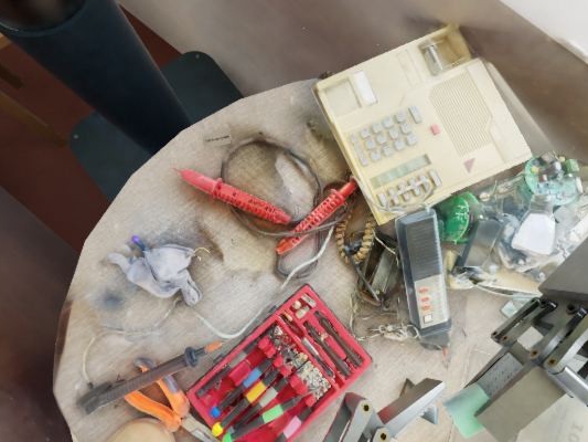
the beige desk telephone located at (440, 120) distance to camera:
39.9 cm.
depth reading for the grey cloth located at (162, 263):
41.0 cm.
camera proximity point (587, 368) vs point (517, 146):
Point (587, 368).
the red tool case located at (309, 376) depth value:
41.0 cm.
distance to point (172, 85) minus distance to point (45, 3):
62.2 cm.
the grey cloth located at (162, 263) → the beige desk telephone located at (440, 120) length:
41.6 cm.
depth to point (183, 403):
39.9 cm.
